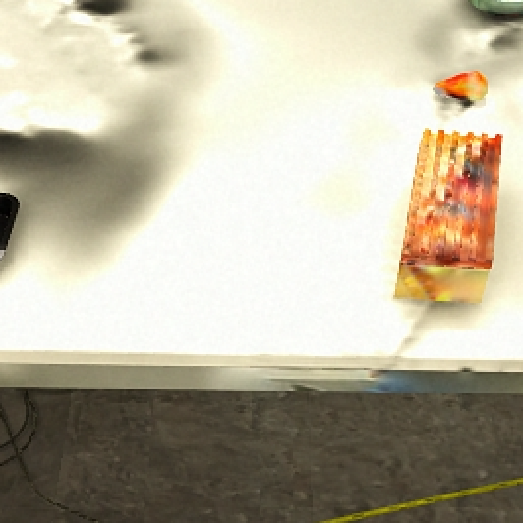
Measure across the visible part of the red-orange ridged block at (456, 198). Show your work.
True span: about 9.8 cm
Edges: (413, 195), (497, 202)
Span in the image = sqrt((497 - 413)^2 + (202 - 195)^2) = 84 px
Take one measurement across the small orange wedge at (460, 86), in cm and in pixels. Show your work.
True span: about 7.2 cm
Edges: (434, 86), (487, 86)
Span in the image = 487 - 434 = 53 px
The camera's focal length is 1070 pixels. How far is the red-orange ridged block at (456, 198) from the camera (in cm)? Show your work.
Depth = focal length * true span / span in the image = 1070 * 9.8 / 84 = 124.8 cm
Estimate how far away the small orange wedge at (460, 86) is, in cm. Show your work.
Depth = focal length * true span / span in the image = 1070 * 7.2 / 53 = 145.4 cm
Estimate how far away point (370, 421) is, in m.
2.04
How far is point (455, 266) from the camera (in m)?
1.17
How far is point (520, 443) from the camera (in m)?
2.04
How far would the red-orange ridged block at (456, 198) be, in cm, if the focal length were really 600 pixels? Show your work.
Depth = focal length * true span / span in the image = 600 * 9.8 / 84 = 70.0 cm
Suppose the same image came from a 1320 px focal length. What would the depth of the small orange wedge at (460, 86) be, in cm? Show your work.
Depth = focal length * true span / span in the image = 1320 * 7.2 / 53 = 179.3 cm
